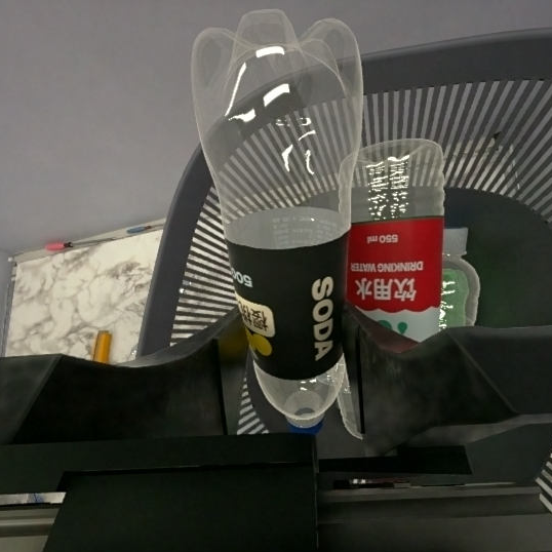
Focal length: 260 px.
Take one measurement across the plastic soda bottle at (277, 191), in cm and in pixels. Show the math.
Actual size ≈ 16.7 cm
Endpoints: (277, 9), (277, 408)
Size in the image = 408 - 9 = 399 px
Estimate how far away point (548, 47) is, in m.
0.105
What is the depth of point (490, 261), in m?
0.265
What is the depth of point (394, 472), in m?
0.070
